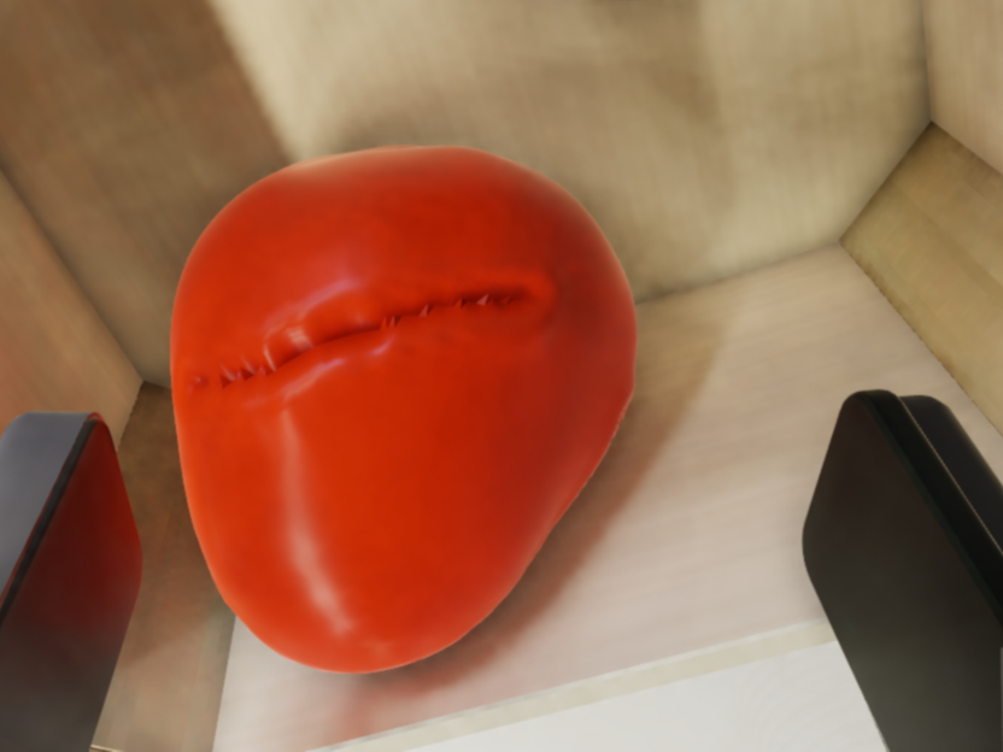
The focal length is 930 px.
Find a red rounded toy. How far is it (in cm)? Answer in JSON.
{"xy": [365, 323], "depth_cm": 8.4}
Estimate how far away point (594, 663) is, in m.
0.097
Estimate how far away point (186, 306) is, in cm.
9.4
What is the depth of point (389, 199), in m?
0.089
